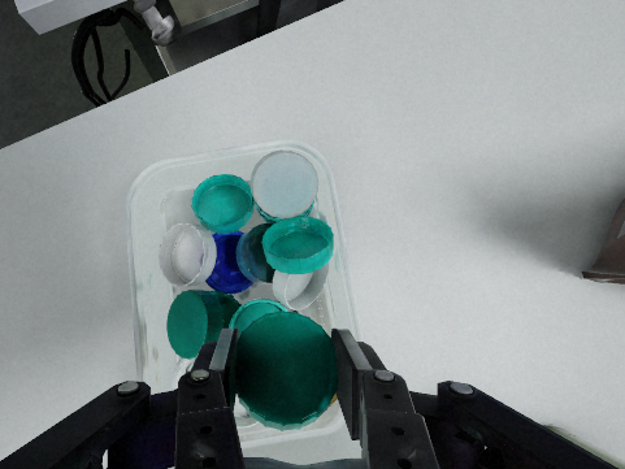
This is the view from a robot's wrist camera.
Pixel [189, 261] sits 0.223 m from the camera.
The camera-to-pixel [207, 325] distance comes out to 0.198 m.
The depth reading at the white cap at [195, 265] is 0.220 m.
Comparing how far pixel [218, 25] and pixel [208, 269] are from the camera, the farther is pixel [218, 25].
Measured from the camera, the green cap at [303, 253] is 0.206 m away.
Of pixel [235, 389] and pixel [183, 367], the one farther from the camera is pixel [183, 367].
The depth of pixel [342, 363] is 0.128 m.
